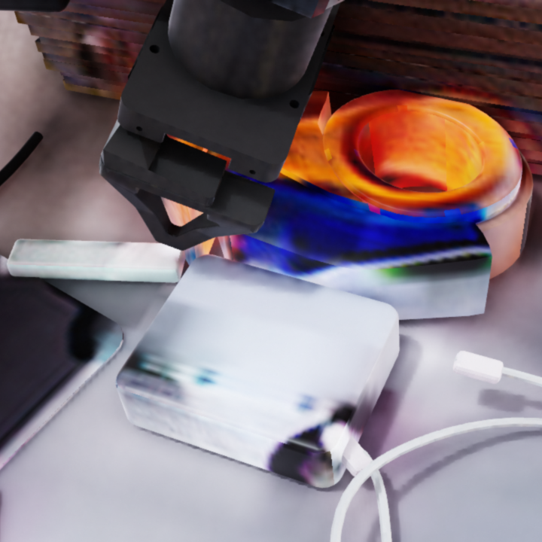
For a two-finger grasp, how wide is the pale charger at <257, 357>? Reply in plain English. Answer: The pale charger at <257, 357> has a width of 10.0 centimeters.
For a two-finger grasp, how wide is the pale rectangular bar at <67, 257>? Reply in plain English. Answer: The pale rectangular bar at <67, 257> has a width of 1.9 centimeters.
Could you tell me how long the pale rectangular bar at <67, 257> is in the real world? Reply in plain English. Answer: Measured along its longest side, the pale rectangular bar at <67, 257> is about 8.4 centimeters.
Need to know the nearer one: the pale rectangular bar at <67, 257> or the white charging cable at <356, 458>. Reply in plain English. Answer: Comparing the pale rectangular bar at <67, 257> with the white charging cable at <356, 458>, the nearer to the camera is the white charging cable.
